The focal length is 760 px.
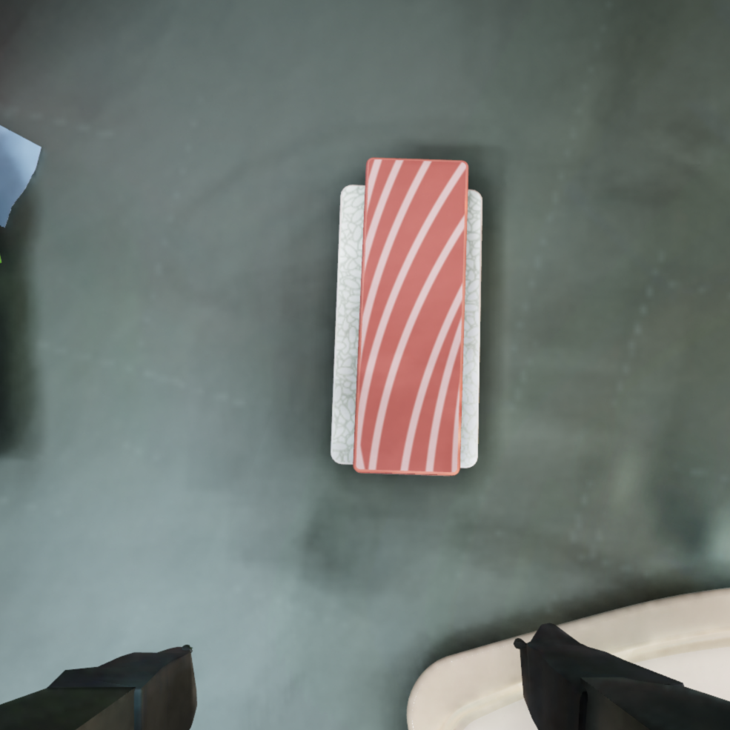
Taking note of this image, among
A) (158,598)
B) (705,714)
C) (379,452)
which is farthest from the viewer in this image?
(158,598)

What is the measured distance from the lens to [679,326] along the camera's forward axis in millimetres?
209

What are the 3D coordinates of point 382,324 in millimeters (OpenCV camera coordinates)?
(4, -9, 177)

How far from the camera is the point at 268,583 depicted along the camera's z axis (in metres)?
0.202

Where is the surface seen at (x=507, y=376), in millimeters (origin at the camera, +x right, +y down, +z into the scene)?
(39, 3, 208)

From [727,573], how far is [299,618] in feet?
0.376

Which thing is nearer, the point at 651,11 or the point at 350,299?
the point at 350,299

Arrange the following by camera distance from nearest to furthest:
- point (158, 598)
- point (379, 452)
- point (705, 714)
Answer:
1. point (705, 714)
2. point (379, 452)
3. point (158, 598)

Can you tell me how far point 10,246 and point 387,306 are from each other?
0.361 feet

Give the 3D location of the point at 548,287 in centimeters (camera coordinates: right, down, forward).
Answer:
(5.1, -2.1, 21.0)

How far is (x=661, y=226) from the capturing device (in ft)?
0.696

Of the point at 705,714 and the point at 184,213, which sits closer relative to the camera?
the point at 705,714

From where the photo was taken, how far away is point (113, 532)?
0.203 meters

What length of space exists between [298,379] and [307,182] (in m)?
0.055

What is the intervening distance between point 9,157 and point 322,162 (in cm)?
8.7

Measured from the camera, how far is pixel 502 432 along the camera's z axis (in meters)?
0.206

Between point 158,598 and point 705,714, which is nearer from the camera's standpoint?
point 705,714

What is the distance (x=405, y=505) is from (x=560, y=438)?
0.046m

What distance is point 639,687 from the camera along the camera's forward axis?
0.374 feet

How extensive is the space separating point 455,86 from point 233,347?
9.7 centimetres

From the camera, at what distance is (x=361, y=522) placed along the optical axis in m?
0.204

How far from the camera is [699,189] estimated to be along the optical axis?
213mm

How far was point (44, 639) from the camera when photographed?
0.658 feet
